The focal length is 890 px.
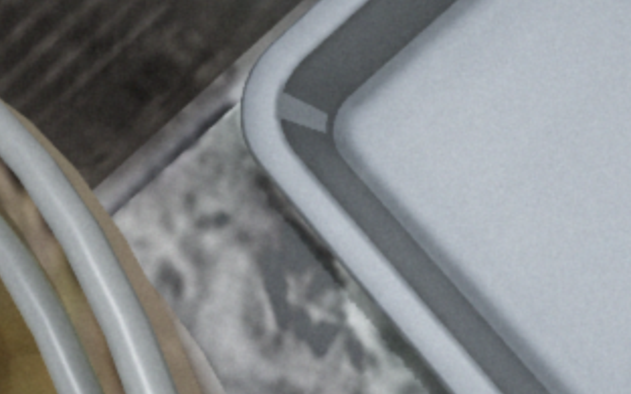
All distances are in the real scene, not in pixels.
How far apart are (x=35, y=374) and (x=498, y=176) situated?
18.8 centimetres

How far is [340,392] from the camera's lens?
30.6 centimetres

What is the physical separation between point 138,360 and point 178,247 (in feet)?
0.856

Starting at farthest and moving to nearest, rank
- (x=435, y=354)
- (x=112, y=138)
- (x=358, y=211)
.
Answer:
1. (x=112, y=138)
2. (x=358, y=211)
3. (x=435, y=354)

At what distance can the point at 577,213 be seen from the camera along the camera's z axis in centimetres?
30.0

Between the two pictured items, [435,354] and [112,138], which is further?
[112,138]

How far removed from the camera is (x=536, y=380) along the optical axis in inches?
11.19

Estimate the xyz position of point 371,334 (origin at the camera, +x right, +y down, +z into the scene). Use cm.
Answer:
(1.9, 4.8, 30.8)

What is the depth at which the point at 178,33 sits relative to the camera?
0.296 meters

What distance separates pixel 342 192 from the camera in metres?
0.295

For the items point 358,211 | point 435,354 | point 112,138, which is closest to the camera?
point 435,354

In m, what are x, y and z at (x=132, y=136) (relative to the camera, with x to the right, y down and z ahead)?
(-0.067, -0.022, 0.325)

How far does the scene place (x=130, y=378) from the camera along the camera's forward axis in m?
0.073

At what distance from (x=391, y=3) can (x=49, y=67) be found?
115 millimetres

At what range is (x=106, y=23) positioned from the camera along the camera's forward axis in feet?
0.879

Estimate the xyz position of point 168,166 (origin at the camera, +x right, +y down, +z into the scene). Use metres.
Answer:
(-0.056, -0.011, 0.340)

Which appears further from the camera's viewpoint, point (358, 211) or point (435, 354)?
point (358, 211)

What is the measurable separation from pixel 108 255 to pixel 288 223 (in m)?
0.244

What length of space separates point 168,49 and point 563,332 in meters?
0.159

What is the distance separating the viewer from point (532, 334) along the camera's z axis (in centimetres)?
29.4

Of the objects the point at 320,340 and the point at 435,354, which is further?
the point at 320,340

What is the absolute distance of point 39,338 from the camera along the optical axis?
0.289 feet

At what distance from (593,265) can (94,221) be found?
0.240 m
